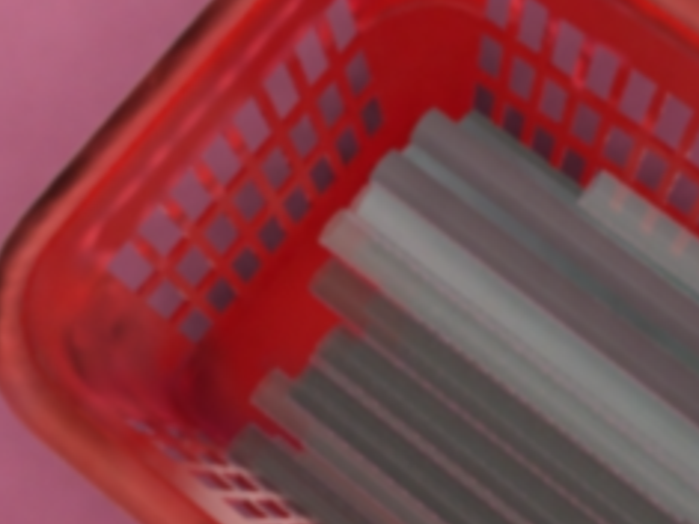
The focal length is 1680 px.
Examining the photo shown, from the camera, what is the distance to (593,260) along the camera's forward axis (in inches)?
14.45

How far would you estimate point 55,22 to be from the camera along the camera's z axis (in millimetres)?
433

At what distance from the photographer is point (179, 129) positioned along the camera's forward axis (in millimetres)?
329

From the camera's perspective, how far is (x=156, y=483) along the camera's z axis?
0.991 ft

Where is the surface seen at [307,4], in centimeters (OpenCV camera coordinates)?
(-0.8, -5.2, 34.0)

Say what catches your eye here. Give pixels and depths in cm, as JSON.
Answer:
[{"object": "loose pen barrel", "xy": [480, 397], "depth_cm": 36.2}, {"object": "red plastic basket", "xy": [81, 358], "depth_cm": 33.6}]

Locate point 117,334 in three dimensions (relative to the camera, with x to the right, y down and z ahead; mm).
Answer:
(-49, 15, 355)

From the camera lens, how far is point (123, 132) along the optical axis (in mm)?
319

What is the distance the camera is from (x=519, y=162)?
38.3 centimetres

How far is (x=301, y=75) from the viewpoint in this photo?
35.7 centimetres

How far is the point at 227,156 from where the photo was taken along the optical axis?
1.374ft
